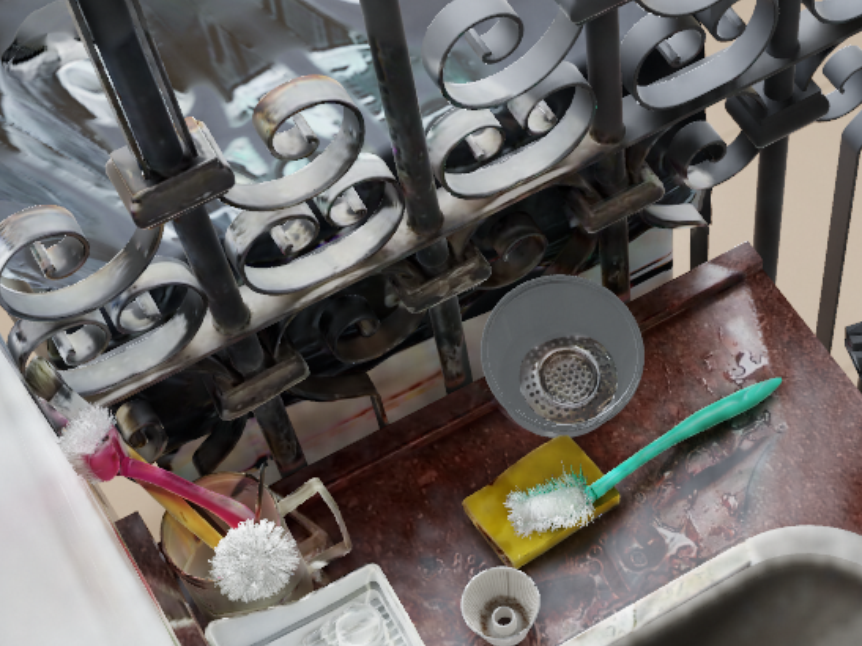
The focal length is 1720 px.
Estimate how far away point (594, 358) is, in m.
1.411
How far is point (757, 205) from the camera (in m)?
1.568
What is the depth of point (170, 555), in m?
1.281
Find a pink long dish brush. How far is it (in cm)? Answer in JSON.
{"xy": [90, 440], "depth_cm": 116.7}
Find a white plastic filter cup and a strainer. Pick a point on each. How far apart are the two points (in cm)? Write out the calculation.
White plastic filter cup: at (514, 602), depth ~ 138.0 cm
Strainer: at (560, 363), depth ~ 140.7 cm
Difference across the image ~ 19.6 cm
Depth difference = 140.7 - 138.0 = 2.7 cm
Distance = sqrt(difference across the image**2 + depth difference**2) = sqrt(19.6**2 + 2.7**2) = 19.8 cm
